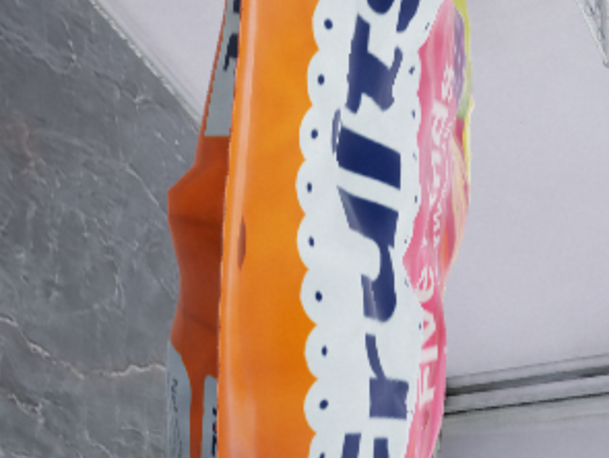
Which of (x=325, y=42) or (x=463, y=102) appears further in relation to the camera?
(x=463, y=102)

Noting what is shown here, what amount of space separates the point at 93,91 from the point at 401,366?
42.5 centimetres

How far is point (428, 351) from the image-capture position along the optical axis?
0.437 ft

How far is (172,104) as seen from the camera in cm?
57.1

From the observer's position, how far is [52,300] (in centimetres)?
44.6

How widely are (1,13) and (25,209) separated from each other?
101 millimetres

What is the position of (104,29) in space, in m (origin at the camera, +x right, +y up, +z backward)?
(-0.115, 0.114, -0.527)

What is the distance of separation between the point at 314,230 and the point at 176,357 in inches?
0.80

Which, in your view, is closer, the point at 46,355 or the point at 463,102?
the point at 463,102

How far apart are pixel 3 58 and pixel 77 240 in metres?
0.098

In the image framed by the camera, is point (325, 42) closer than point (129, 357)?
Yes

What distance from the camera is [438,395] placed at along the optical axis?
14.0 cm

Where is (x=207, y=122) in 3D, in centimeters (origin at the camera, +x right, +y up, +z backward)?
(-1.0, 1.1, -9.3)

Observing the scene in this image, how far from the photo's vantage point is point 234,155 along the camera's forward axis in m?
0.072

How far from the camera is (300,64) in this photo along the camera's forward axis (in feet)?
0.290

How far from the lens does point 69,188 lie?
47.3 centimetres

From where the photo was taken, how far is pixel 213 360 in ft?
0.295
